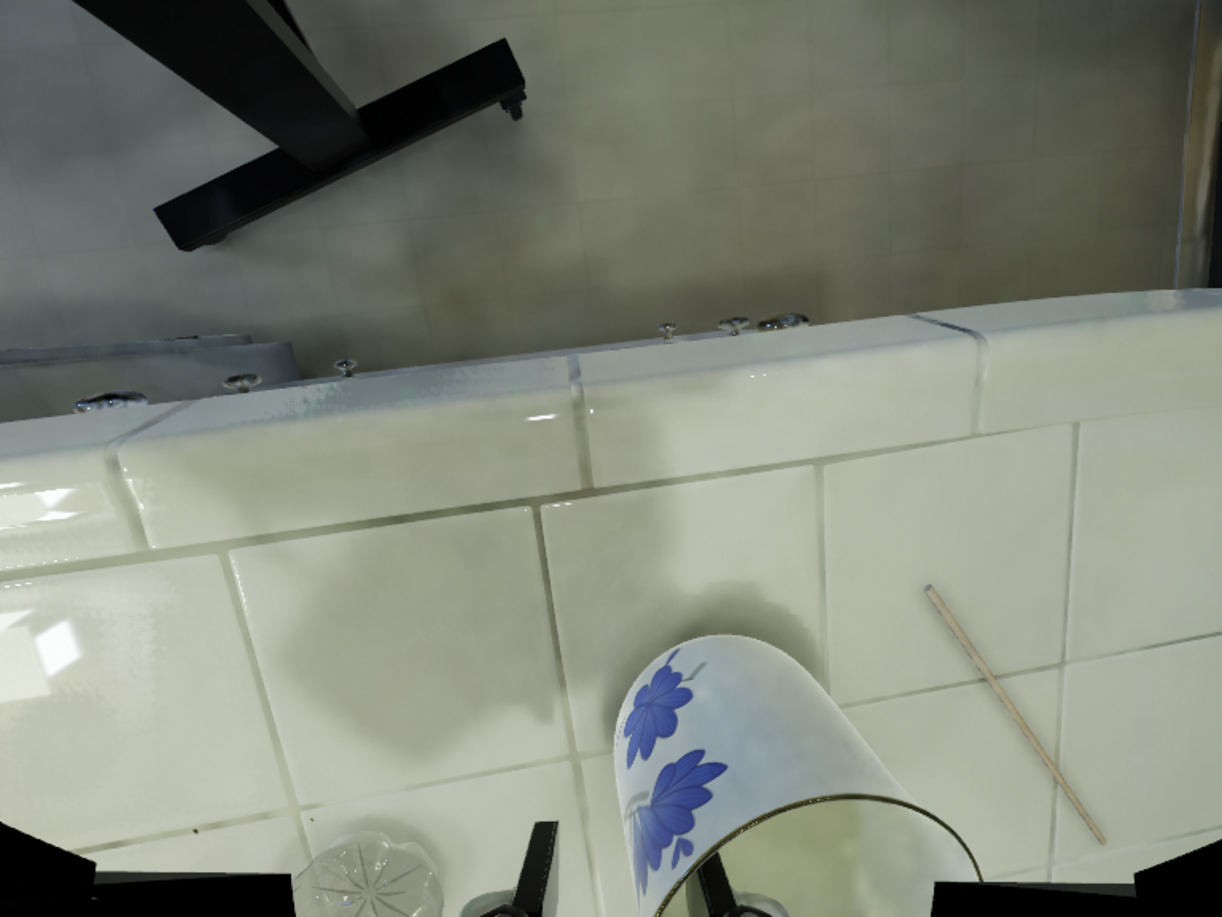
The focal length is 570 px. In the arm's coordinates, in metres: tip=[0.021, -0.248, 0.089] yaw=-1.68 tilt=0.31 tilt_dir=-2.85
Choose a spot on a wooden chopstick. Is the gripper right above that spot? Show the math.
Wooden chopstick: pixel (987, 675)
Where the gripper would land: (596, 699)
Offset right in the picture ≈ 0.171 m
Offset up in the picture ≈ 0.000 m
Picture right, in the arm's axes = (cos(yaw), sin(yaw)) = (cos(-1.68), sin(-1.68)) = (-0.109, -0.994)
Picture up, in the arm's axes = (-sin(yaw), cos(yaw)) = (0.994, -0.109)
Move = offset right * picture right + offset up * picture up = 0.171 * (-0.109, -0.994) + 0.000 * (0.994, -0.109) = (-0.019, -0.170) m
Target = tip + move = (0.021, -0.248) + (-0.019, -0.170) = (0.002, -0.418) m
Length of the move = sqrt((-0.019)^2 + (-0.170)^2) = 0.171 m
Lined up (within 0.02 m)? 0.171 >= 0.02, so no
